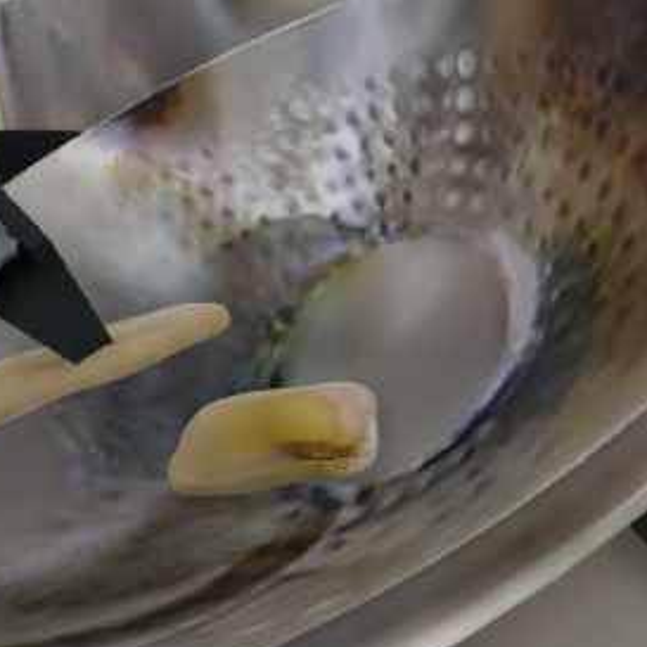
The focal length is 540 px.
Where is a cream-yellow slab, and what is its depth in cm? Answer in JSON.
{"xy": [233, 463], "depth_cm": 18.4}
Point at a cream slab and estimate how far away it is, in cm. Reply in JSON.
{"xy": [171, 332], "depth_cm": 13.7}
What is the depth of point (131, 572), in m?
0.14
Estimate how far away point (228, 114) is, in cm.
29.3
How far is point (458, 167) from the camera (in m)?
0.24
